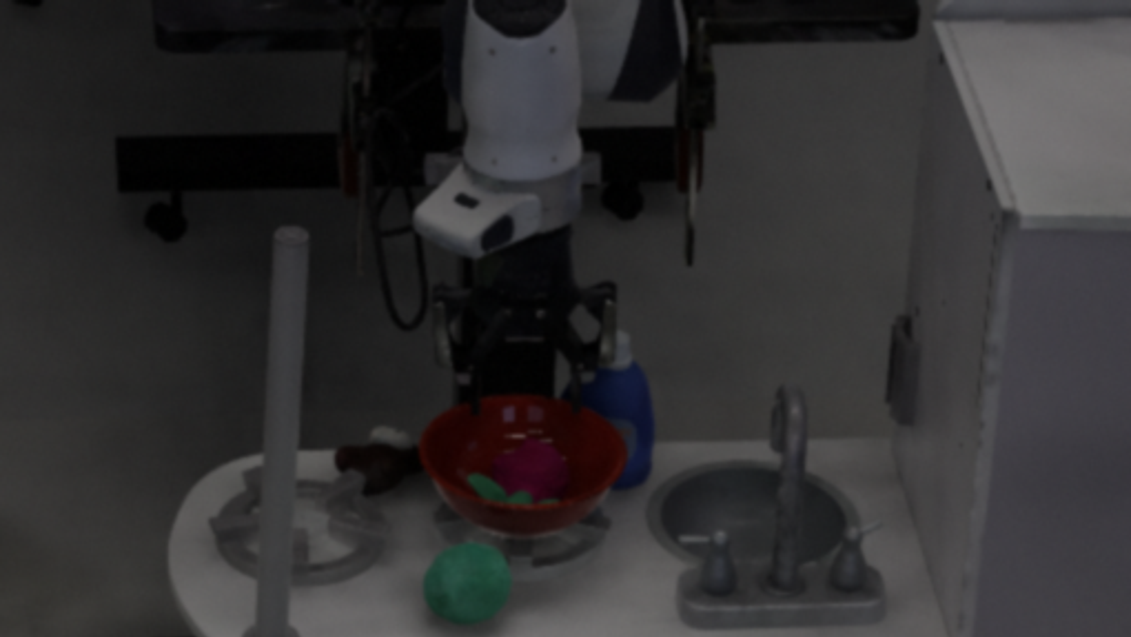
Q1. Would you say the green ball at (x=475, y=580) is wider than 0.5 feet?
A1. no

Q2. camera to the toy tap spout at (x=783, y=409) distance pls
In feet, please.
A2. 11.9

